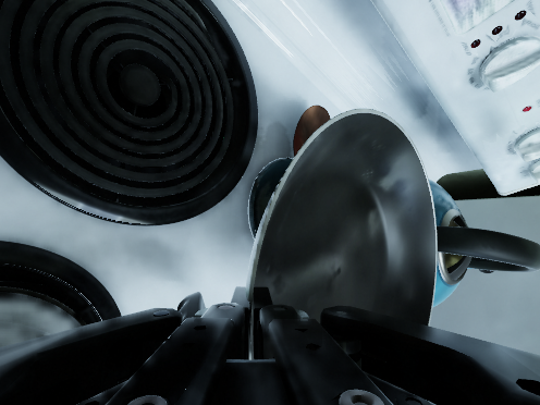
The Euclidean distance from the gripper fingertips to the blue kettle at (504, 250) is 28 cm.
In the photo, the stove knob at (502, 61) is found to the right of the gripper.
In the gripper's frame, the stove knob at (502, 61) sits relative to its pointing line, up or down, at 21 cm up.
